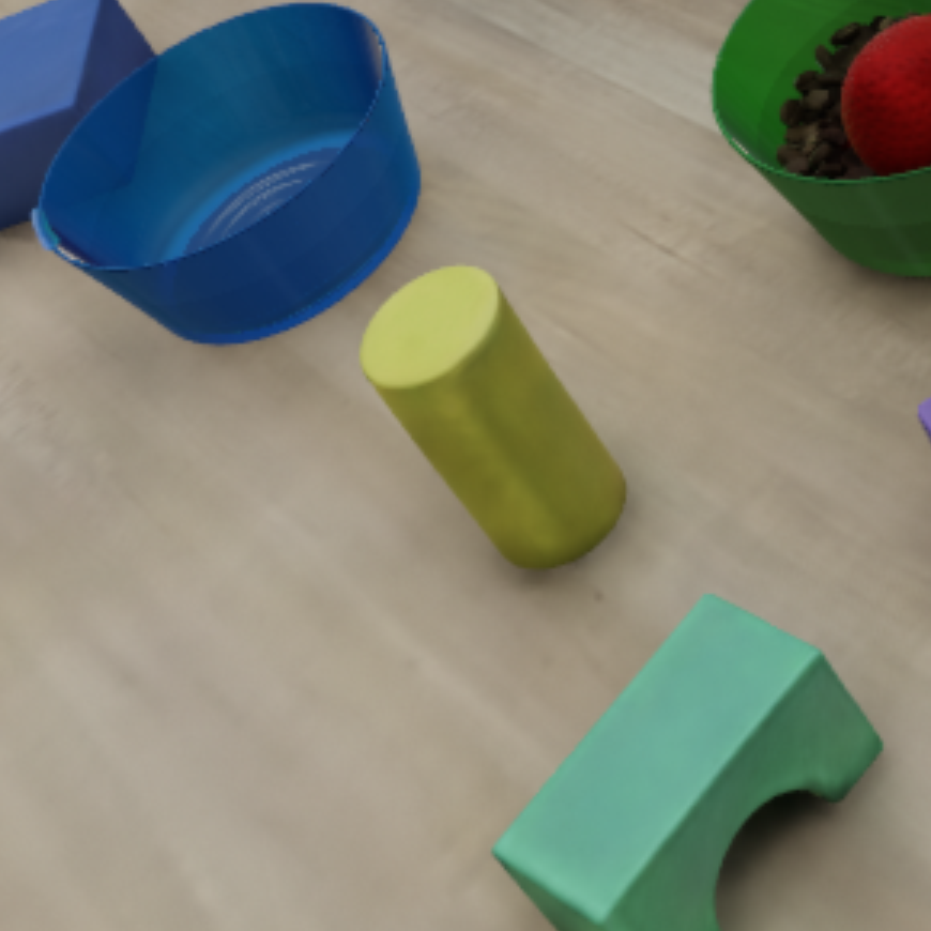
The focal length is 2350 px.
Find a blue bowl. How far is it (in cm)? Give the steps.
Location: (207, 142)
Endpoints: (74, 266), (400, 102)
Apparent span = √((400 - 74)² + (266 - 102)²) = 365 px
Physical span ≈ 11.4 cm
Depth = focal length · physical span / apparent span = 2350 · 11.4 / 365 = 73.4 cm
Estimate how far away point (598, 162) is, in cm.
72.3
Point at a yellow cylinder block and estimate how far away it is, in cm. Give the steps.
Location: (553, 505)
Endpoints: (402, 289), (589, 552)
Apparent span = √((589 - 402)² + (552 - 289)²) = 323 px
Physical span ≈ 8.4 cm
Depth = focal length · physical span / apparent span = 2350 · 8.4 / 323 = 61.1 cm
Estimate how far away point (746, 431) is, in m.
0.62
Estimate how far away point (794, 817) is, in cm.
52.6
